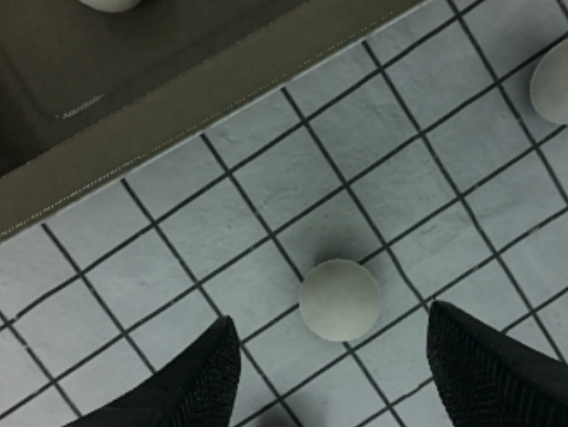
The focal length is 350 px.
From the viewpoint of this photo, pixel (14, 61) is 18.7 centimetres away.
As far as I can tell, pixel (19, 6) is 18.7 centimetres from the camera.
The real-world distance between pixel (152, 303) and pixel (14, 61) is approximately 13.7 centimetres.
distance from pixel (124, 298) to pixel (312, 341) is roughly 10.4 centimetres
In camera coordinates, pixel (124, 298) has a depth of 18.8 centimetres.
Relative to the camera, pixel (241, 178) sits at a depth of 18.7 centimetres.
From the viewpoint of this photo, pixel (152, 303) is 18.8 centimetres away.
